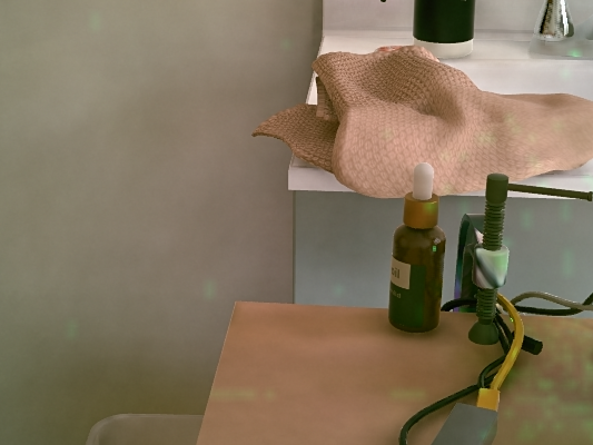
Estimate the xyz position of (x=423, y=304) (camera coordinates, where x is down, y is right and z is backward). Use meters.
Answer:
(0.054, 0.084, -0.816)

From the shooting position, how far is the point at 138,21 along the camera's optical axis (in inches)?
56.41

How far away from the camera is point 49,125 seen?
148.8cm

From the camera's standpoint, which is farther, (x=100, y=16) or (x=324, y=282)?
(x=100, y=16)

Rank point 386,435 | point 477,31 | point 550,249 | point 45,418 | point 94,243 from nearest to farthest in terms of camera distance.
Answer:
point 386,435 < point 550,249 < point 477,31 < point 94,243 < point 45,418

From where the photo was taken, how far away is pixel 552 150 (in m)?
0.965

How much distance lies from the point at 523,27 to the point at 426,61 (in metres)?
0.389

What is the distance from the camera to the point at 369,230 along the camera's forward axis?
3.317 feet

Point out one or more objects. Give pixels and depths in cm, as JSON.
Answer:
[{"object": "faucet handle", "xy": [554, 27], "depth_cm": 131.3}, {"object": "pinkish-beige towel", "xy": [401, 108], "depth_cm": 97.9}, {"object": "small dropper bottle", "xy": [412, 258], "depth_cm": 80.5}]

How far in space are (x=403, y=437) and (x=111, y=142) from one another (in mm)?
877

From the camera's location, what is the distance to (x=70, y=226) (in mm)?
1537

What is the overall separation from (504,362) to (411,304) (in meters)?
0.079

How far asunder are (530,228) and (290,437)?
0.374m

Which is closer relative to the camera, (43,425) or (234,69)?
(234,69)

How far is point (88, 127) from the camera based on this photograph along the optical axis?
1486 mm

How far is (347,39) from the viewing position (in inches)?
54.51

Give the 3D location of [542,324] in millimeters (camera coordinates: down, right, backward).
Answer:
(70, 168, -845)

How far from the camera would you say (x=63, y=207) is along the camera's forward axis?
152.8cm
